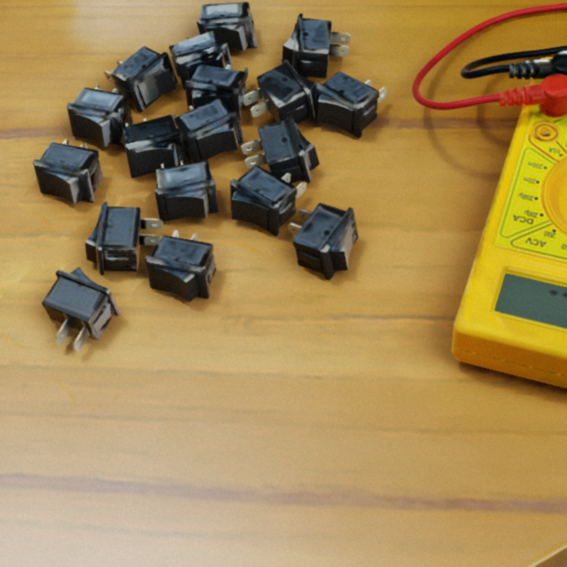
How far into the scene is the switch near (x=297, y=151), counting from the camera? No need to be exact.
About 0.40 meters.
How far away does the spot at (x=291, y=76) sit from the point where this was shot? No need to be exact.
About 0.42 meters.
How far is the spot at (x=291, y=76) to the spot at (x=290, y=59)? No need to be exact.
About 0.02 meters.
